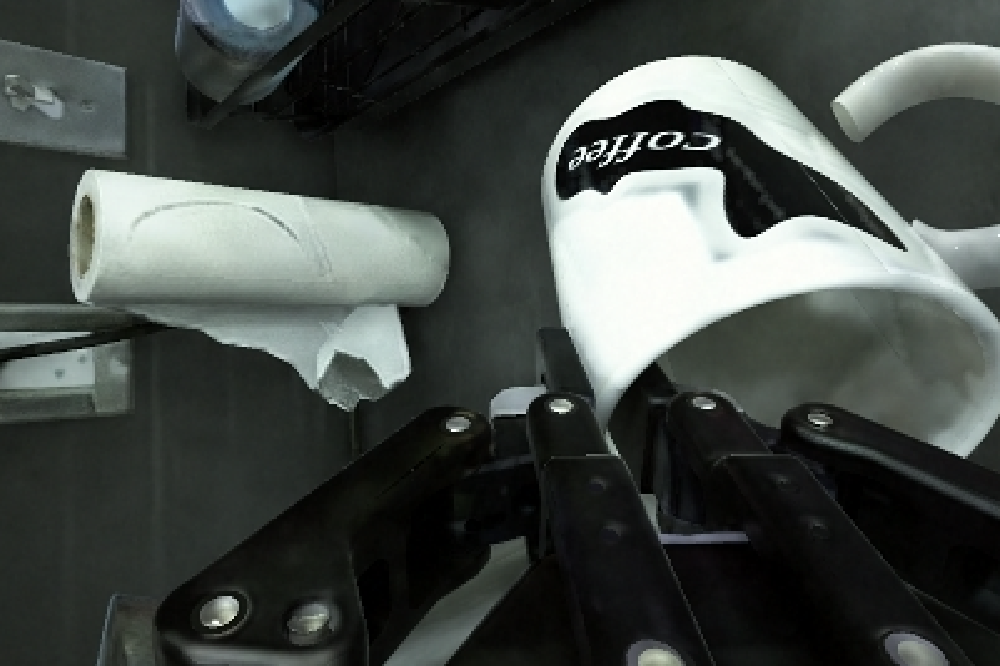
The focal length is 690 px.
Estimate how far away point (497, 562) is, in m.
0.223
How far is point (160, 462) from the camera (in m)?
0.434
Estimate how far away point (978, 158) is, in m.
0.234
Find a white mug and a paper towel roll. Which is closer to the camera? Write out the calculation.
White mug: pixel (714, 258), depth ≈ 13.0 cm
Paper towel roll: pixel (310, 250), depth ≈ 38.1 cm
Comparison: 13.0 < 38.1
Closer to the camera: white mug
